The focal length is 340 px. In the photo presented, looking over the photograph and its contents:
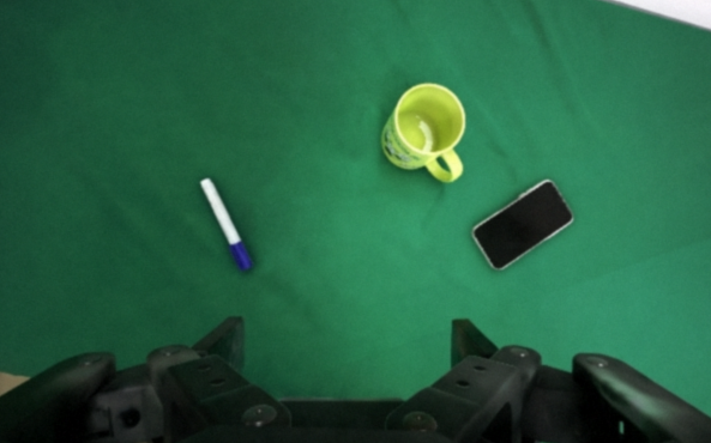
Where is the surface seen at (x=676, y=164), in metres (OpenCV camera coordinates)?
(0.509, -0.090, 0.541)

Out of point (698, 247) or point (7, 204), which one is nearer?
point (7, 204)

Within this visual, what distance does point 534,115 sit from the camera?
51.9 cm

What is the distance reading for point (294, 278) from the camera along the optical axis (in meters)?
0.47

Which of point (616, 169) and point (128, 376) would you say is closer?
point (128, 376)

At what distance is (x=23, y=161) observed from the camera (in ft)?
1.41

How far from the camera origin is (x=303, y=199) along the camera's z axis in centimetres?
47.7

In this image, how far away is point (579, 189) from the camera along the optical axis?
0.52 metres

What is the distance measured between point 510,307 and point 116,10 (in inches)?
26.94

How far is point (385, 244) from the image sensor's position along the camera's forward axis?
0.49 meters

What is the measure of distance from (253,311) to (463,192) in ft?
1.12

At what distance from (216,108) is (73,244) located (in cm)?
25.5

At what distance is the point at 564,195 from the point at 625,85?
8.09 inches

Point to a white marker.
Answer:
(209, 194)

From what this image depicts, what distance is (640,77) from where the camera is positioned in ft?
1.77

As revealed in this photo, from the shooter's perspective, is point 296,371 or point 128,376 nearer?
point 128,376

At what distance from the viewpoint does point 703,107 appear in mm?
551

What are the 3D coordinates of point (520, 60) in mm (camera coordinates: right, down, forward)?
(252, -246, 521)

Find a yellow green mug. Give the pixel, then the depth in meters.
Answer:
(435, 126), 0.488 meters

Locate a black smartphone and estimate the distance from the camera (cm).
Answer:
(548, 218), 50.5 cm
